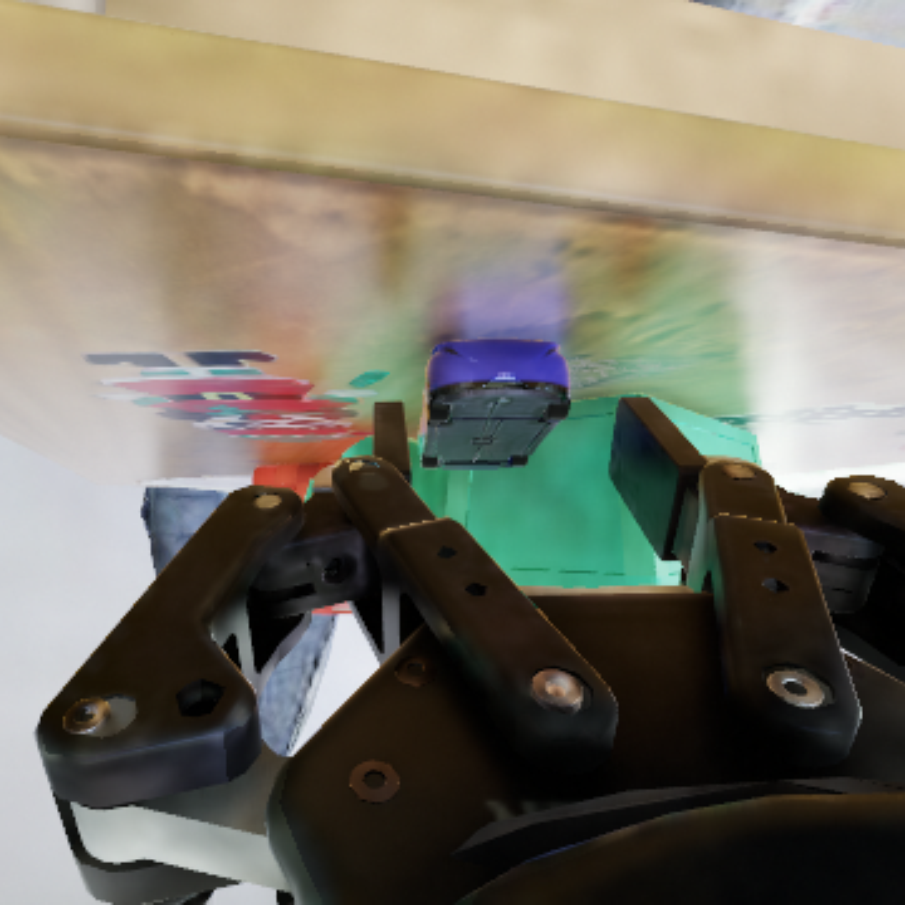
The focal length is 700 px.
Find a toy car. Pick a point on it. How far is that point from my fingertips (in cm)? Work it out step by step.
Where the fingertips would meet: pixel (506, 432), depth ≈ 17.2 cm
Toy car: pixel (516, 411), depth ≈ 16.0 cm
Ahead = object depth - fingertip depth = 16.0 - 17.2 = -1.2 cm
Right of the fingertips ≈ 0.0 cm
Down from the fingertips ≈ -0.4 cm
Total distance = √(ahead² + right² + down²) = √((-1.2)² + 0.0² + (-0.4)²) = 1.3 cm
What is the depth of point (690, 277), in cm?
11.9
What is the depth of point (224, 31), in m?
0.134
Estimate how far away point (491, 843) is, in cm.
6.3
